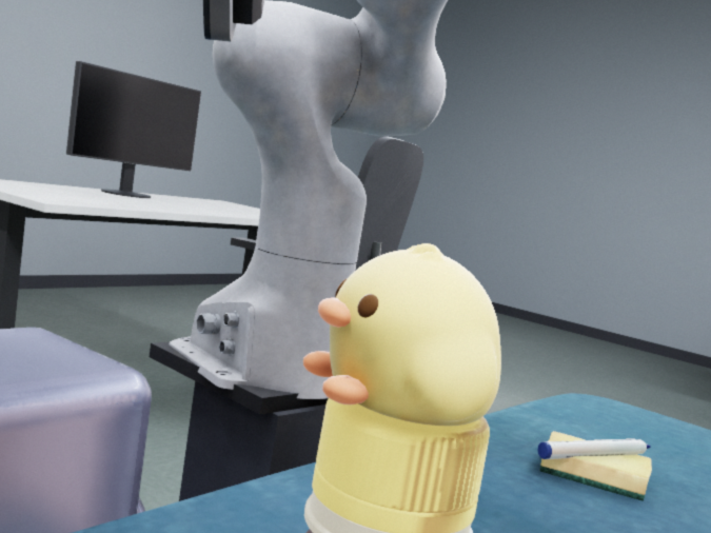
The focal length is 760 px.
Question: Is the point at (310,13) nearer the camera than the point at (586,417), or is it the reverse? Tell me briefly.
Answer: The point at (310,13) is closest.

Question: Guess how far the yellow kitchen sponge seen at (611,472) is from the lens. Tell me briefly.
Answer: It's roughly 0.681 m from the lens.

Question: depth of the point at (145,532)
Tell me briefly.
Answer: Roughly 0.476 m from the viewpoint.

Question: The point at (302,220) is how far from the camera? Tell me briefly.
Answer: The point at (302,220) sits about 0.767 m away.

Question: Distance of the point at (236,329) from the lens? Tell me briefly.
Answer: That's 0.801 m.

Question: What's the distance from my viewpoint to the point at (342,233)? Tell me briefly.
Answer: Its depth is about 0.782 m.

